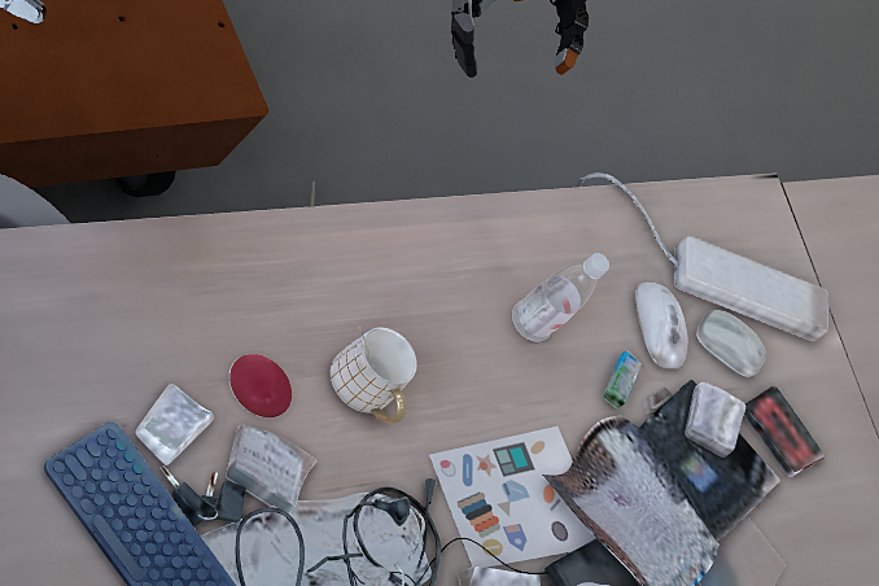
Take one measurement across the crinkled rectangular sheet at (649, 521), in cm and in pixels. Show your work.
Physical size ≈ 23.9 cm
Opposite edges: (581, 442), (699, 580)
Size in pixels = √((699 − 581)² + (580 − 442)²) = 182 px
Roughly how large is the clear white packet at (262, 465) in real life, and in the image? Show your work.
Physical size ≈ 9.8 cm
Opposite edges: (232, 451), (303, 484)
Size in pixels = √((303 − 232)² + (484 − 451)²) = 78 px
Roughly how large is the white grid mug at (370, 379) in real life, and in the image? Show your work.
Physical size ≈ 10.9 cm
Opposite edges: (363, 412), (382, 328)
Size in pixels = √((382 − 363)² + (412 − 328)²) = 86 px
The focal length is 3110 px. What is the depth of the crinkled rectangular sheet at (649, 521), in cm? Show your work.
Distance = focal length × physical size ÷ size in pixels = 3110 × 23.9 ÷ 182 = 408.4 cm
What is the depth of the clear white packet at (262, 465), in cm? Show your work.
Distance = focal length × physical size ÷ size in pixels = 3110 × 9.8 ÷ 78 = 390.7 cm
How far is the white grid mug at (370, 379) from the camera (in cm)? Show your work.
Distance = focal length × physical size ÷ size in pixels = 3110 × 10.9 ÷ 86 = 394.2 cm
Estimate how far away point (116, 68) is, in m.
4.63
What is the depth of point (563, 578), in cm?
397.2
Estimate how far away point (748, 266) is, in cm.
446.8
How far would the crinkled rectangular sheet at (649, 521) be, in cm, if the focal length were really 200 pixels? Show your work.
Distance = focal length × physical size ÷ size in pixels = 200 × 23.9 ÷ 182 = 26.3 cm
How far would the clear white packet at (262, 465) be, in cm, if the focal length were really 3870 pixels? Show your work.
Distance = focal length × physical size ÷ size in pixels = 3870 × 9.8 ÷ 78 = 486.2 cm
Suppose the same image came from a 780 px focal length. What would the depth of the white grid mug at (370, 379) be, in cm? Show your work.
Distance = focal length × physical size ÷ size in pixels = 780 × 10.9 ÷ 86 = 98.9 cm
